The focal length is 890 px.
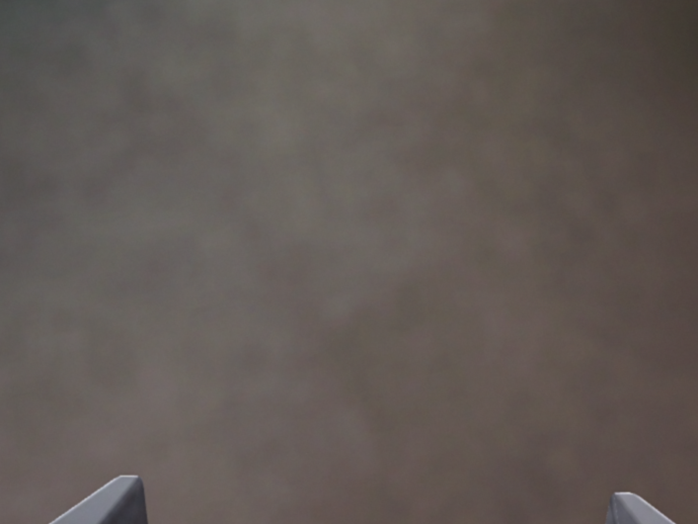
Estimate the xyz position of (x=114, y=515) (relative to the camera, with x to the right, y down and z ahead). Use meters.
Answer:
(-0.026, 0.028, 0.099)

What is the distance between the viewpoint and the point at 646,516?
9.9cm

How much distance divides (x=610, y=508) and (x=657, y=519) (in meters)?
0.01

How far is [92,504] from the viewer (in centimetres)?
9.9

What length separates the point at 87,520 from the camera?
0.311ft

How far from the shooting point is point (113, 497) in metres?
0.10

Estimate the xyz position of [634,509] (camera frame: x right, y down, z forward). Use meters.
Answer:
(0.033, 0.028, 0.102)

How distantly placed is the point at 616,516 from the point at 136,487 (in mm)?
58

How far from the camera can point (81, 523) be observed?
0.09 m

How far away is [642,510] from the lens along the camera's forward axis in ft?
0.33

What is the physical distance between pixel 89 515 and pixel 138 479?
0.01m

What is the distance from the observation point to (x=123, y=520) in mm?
103

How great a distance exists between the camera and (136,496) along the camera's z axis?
0.11m

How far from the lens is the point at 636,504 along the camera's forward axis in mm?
103

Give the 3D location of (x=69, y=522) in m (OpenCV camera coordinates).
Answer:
(-0.029, 0.027, 0.094)
